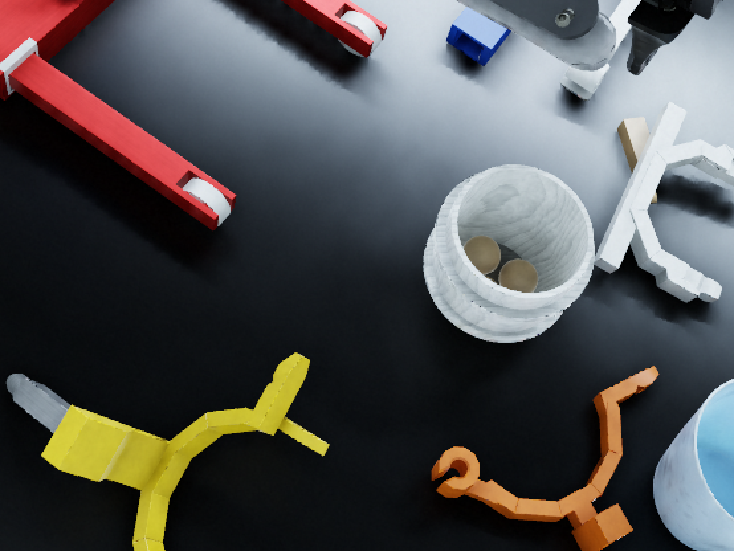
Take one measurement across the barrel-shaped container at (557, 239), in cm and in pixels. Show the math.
Physical size ≈ 9.0 cm
Edges: (445, 315), (570, 189)
Size in the image = √((570 − 445)² + (315 − 189)²) = 177 px
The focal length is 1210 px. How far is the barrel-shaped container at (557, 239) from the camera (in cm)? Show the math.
Depth = focal length × physical size ÷ size in the image = 1210 × 9.0 ÷ 177 = 61.5 cm
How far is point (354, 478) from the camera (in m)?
0.590
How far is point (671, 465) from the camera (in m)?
0.580
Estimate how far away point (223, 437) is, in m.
0.587
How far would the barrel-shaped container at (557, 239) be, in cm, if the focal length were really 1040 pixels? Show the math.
Depth = focal length × physical size ÷ size in the image = 1040 × 9.0 ÷ 177 = 52.9 cm
